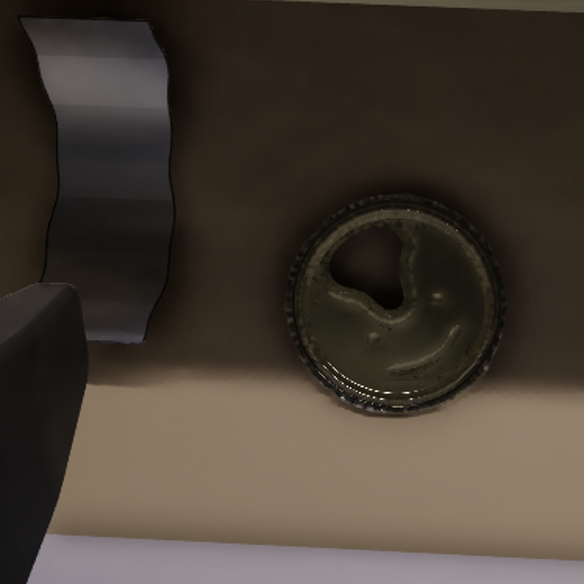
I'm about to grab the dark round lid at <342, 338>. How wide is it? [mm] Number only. 54
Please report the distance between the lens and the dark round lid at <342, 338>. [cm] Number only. 27.5
